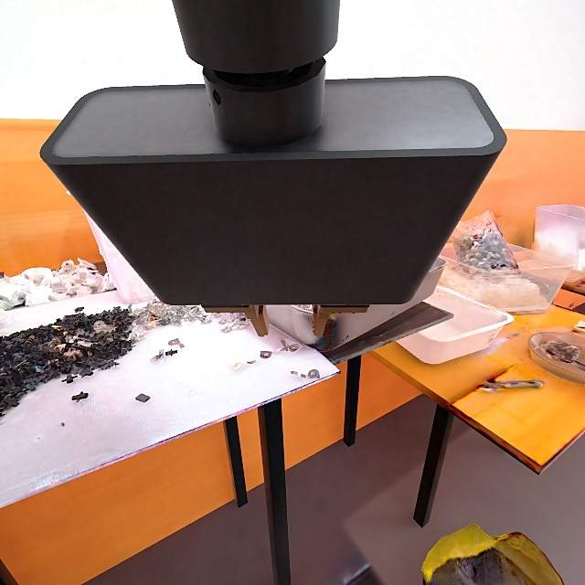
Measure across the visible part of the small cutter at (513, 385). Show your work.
Physical span: about 12.3 cm
Edges: (479, 389), (541, 383)
Span in the image = sqrt((541 - 479)^2 + (389 - 383)^2) = 62 px
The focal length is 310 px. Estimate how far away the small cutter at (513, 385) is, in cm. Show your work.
Depth = focal length * physical span / span in the image = 310 * 12.3 / 62 = 61.5 cm
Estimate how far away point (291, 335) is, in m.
0.308
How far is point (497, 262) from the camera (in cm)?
89.2
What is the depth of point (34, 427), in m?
0.219
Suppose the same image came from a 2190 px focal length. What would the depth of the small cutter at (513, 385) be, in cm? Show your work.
Depth = focal length * physical span / span in the image = 2190 * 12.3 / 62 = 434.5 cm
